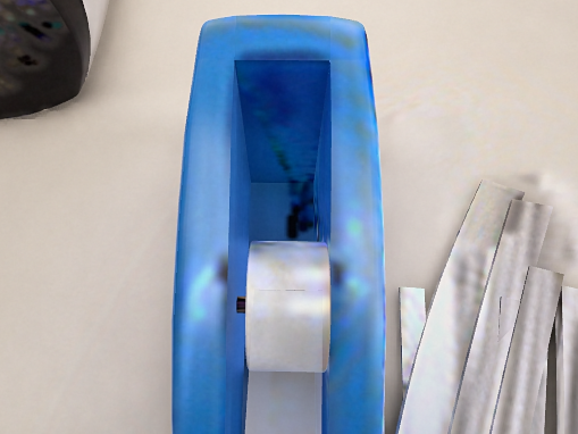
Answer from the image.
Query: What distance is the blue tape dispenser located at (273,372) from the camera at?
Result: 12.9 cm
Query: How far is the spot at pixel (488,143) from me, looking through this camera?
Result: 26.6 cm
Query: From the viewpoint of this shot, is the spot at pixel (558,72) under 10 cm away? True or false?
Result: False
Query: please estimate depth for the spot at pixel (267,24)
Result: 16.6 cm
Query: which of the spot at pixel (127,216) and the spot at pixel (289,32) does the camera see from farther away
Result: The spot at pixel (127,216)
Query: Estimate the distance between the camera and the spot at pixel (336,398).
Result: 14.8 cm
